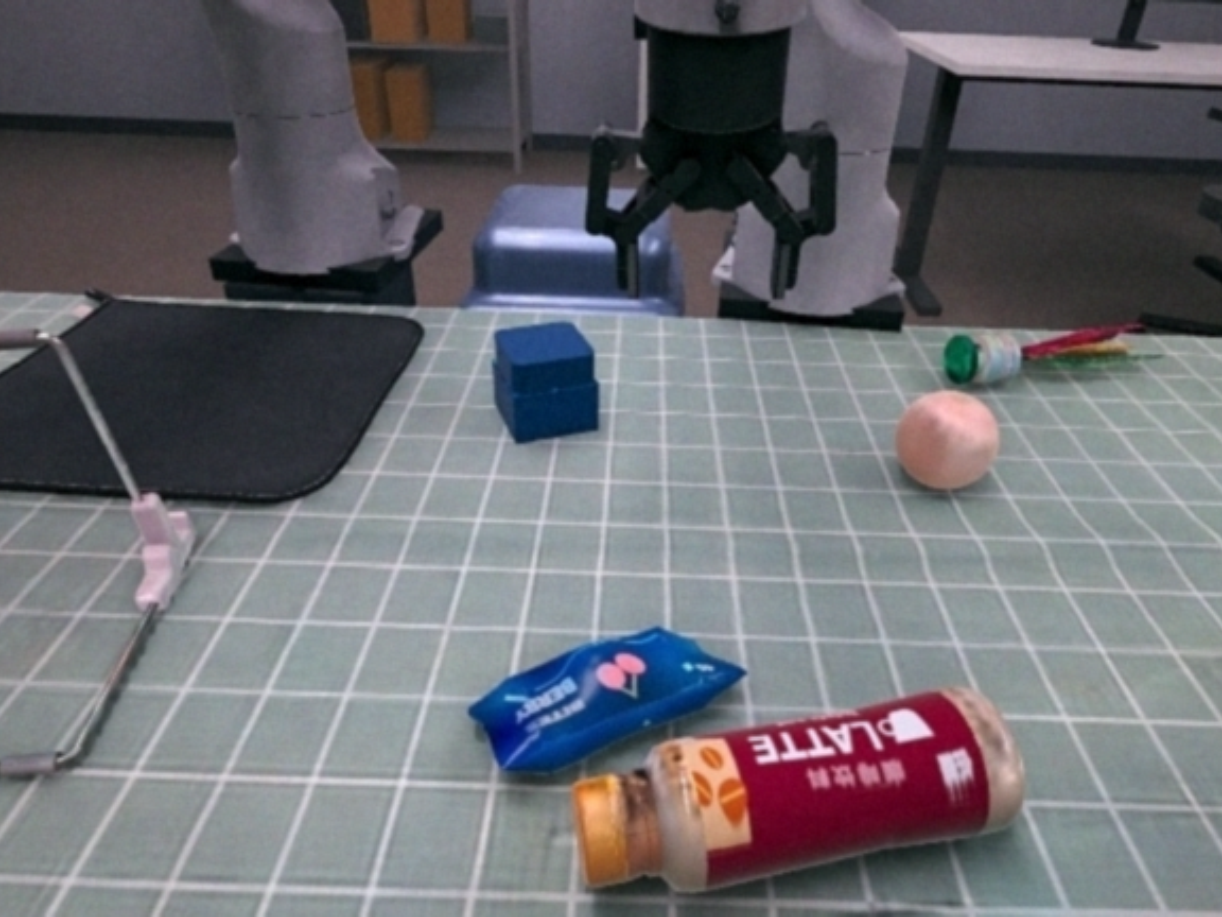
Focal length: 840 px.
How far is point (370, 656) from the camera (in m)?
0.426
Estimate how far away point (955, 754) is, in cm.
32.3
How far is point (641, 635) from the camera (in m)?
0.412
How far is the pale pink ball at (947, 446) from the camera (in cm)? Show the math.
Actual size ≈ 6.3 cm
Edge pixels: (947, 390), (947, 487)
Apparent size = 487 − 390 = 97 px
Depth = focal length × actual size / apparent size = 840 × 6.3 / 97 = 54.6 cm
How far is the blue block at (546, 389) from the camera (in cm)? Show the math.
Actual size ≈ 8.4 cm
Edge pixels: (538, 325), (552, 437)
Apparent size = √((552 − 538)² + (437 − 325)²) = 113 px
Depth = focal length × actual size / apparent size = 840 × 8.4 / 113 = 62.4 cm
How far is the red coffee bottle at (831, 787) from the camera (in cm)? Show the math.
Actual size ≈ 15.5 cm
Edge pixels: (624, 827), (1020, 752)
Apparent size = √((1020 − 624)² + (827 − 752)²) = 403 px
Depth = focal length × actual size / apparent size = 840 × 15.5 / 403 = 32.3 cm
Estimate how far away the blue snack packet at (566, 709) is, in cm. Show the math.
Actual size ≈ 10.9 cm
Edge pixels: (490, 742), (702, 651)
Apparent size = √((702 − 490)² + (742 − 651)²) = 231 px
Depth = focal length × actual size / apparent size = 840 × 10.9 / 231 = 39.6 cm
